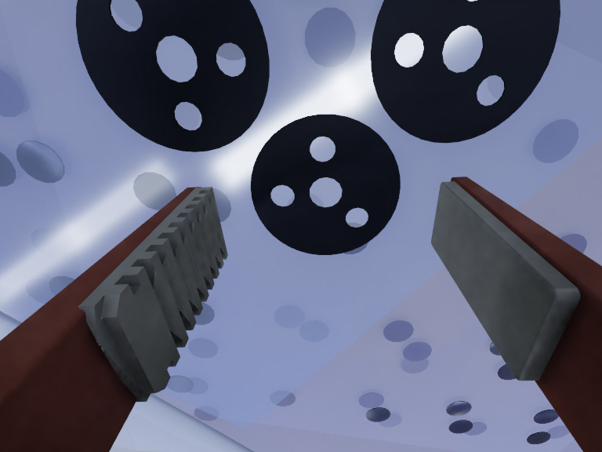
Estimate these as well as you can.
As far as I can tell, the black disc at (306, 191) is 9.2 cm from the camera.
Of the point at (259, 191) and the point at (466, 186), the one sitting further away is the point at (259, 191).
Between the point at (436, 5) and the point at (524, 333), the lens is nearest to the point at (524, 333).
The range from the camera to the point at (449, 110) is 7.8 cm.
The vector from the point at (432, 81) to the black disc at (306, 191) has a length of 4.6 cm.
From the viewpoint of this photo, the point at (432, 81) is 7.5 cm away.
